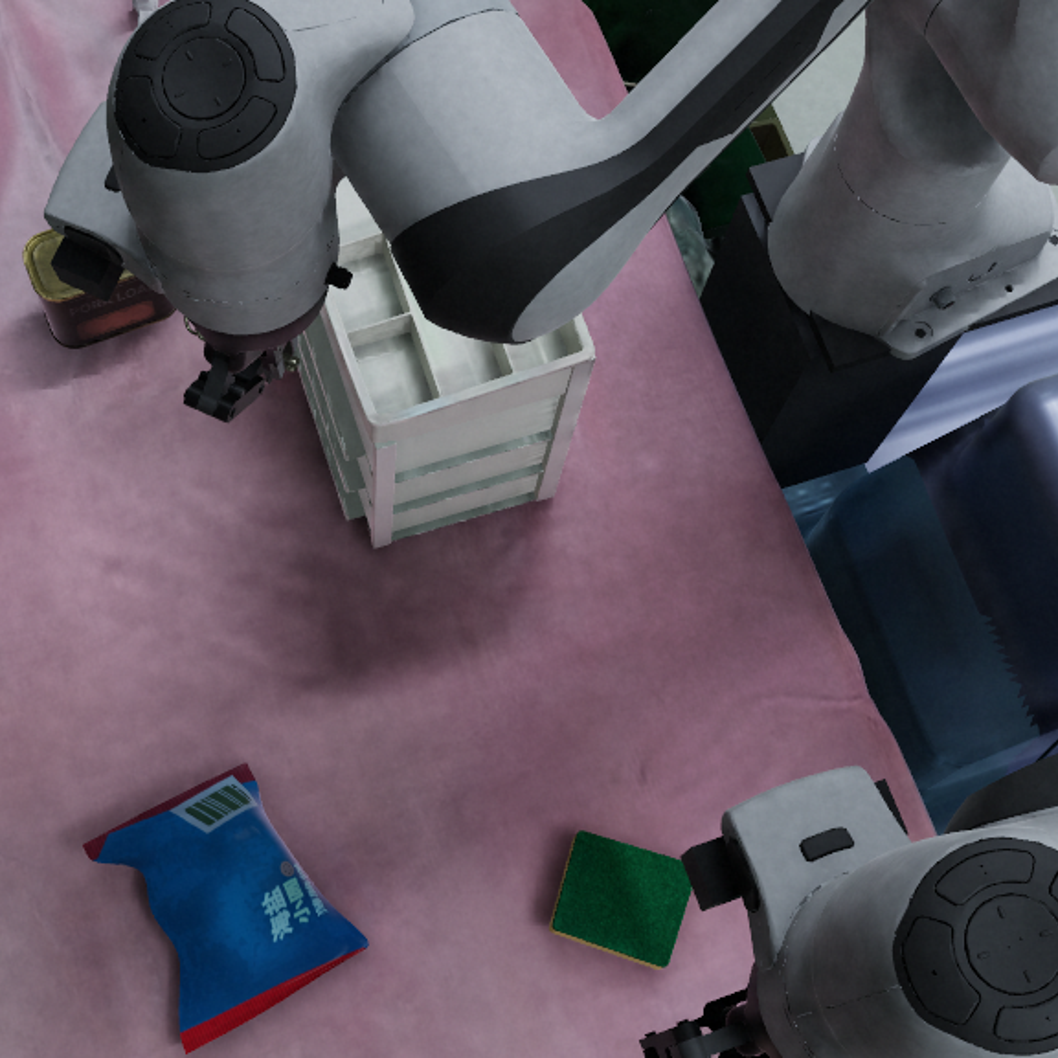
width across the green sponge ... 8.2 cm.
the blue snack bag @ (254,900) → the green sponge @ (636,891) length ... 24.7 cm.
